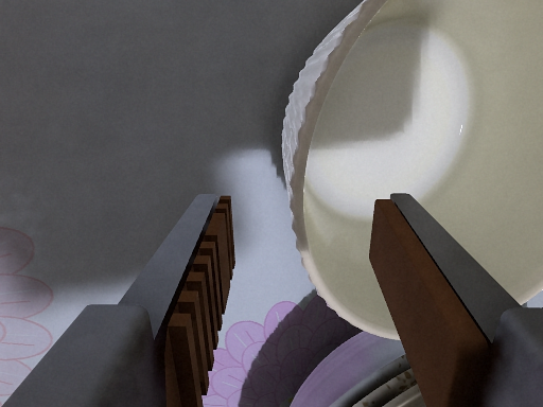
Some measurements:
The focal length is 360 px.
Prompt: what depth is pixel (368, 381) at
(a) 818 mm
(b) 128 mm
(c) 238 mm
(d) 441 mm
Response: (b) 128 mm

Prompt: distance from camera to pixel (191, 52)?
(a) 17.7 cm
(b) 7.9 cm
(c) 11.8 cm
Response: (c) 11.8 cm

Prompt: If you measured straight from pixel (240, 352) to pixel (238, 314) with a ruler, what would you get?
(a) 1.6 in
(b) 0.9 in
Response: (b) 0.9 in

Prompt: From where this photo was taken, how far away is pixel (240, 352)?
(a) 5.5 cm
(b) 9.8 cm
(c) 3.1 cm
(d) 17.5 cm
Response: (d) 17.5 cm

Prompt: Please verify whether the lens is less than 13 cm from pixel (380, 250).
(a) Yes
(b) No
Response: (a) Yes

